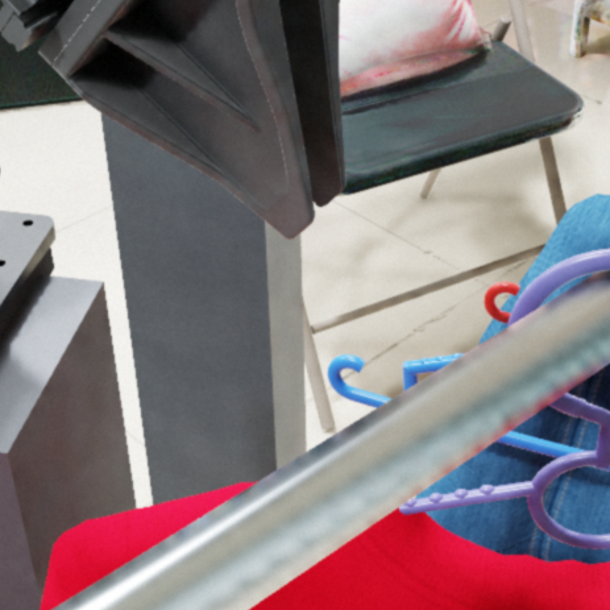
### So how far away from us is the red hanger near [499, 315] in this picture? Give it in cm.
about 60.8 cm

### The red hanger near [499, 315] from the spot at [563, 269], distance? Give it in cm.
about 25.3 cm

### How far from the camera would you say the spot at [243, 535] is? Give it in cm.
about 28.3 cm

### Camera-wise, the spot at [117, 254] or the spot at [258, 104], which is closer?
the spot at [258, 104]

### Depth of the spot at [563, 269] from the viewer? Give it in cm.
about 35.7 cm

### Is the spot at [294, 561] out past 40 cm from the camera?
no

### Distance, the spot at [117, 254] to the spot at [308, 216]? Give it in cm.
about 170.5 cm

